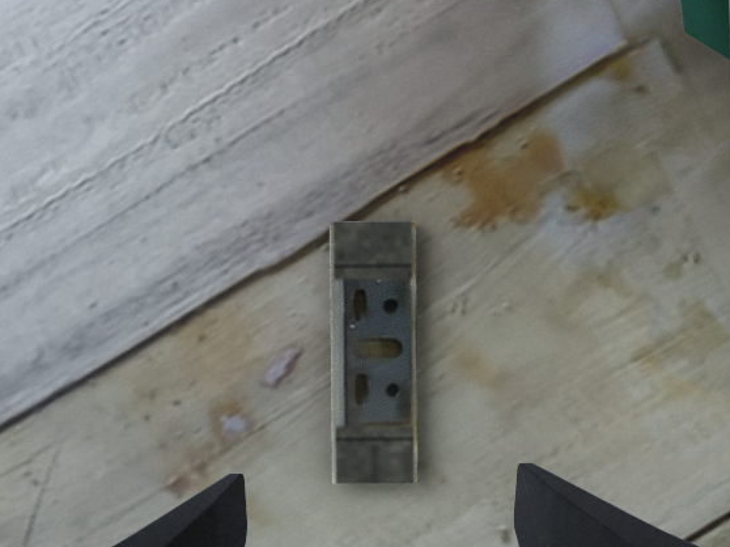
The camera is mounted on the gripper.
Given 5 centimeters, is the spot at (571, 486) nearer the camera than that?
no
Does the grey metal plate at (364, 310) lie beyond 7 centimeters of the camera?
yes
distance camera the spot at (522, 514)
In centimeters, please. A rough figure will do.
Roughly 9 centimeters from the viewpoint.
Checking: how far is the spot at (343, 225) from my camera right now in centimeters? A rough figure will do.
14 centimeters.
i need the depth for the spot at (411, 398)
In centimeters, please. A rough figure will do.
15 centimeters.
How far is the grey metal plate at (364, 310) to the spot at (348, 225) in centimeters? A rough figure will do.
Estimated: 3 centimeters.
